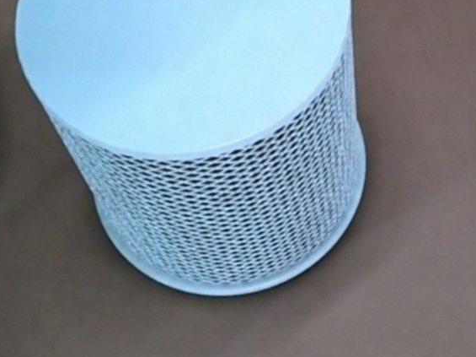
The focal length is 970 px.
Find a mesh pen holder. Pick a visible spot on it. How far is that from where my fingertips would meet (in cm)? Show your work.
Where the fingertips would meet: at (315, 334), depth: about 12.5 cm
Mesh pen holder: at (229, 27), depth: about 24.1 cm
Ahead = object depth - fingertip depth = 24.1 - 12.5 = 11.6 cm
Right of the fingertips: about -2.8 cm
Down from the fingertips: about -4.9 cm
Straight-line distance = sqrt(ahead^2 + right^2 + down^2) = sqrt(11.6^2 + (-2.8)^2 + (-4.9)^2) = 12.9 cm
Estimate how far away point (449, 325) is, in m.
0.305
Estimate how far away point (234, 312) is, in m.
0.306
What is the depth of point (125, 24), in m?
0.241
